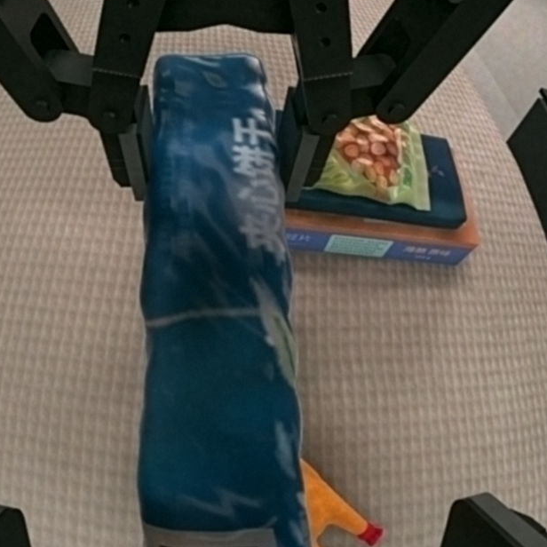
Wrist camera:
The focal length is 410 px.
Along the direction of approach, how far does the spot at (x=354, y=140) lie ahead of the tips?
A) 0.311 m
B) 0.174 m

B) 0.174 m

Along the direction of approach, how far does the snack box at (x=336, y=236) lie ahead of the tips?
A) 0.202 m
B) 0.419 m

A) 0.202 m

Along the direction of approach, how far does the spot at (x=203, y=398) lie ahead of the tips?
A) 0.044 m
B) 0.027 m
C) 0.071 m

B) 0.027 m

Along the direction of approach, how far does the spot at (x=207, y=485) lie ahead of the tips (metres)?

0.016 m

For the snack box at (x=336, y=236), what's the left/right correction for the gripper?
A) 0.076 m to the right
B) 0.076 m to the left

A) 0.076 m to the right

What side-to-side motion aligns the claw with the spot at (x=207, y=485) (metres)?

0.007 m to the left

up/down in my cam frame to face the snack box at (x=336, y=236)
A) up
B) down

A) up

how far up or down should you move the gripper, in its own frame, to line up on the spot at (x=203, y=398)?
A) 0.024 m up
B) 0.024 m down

A) 0.024 m up

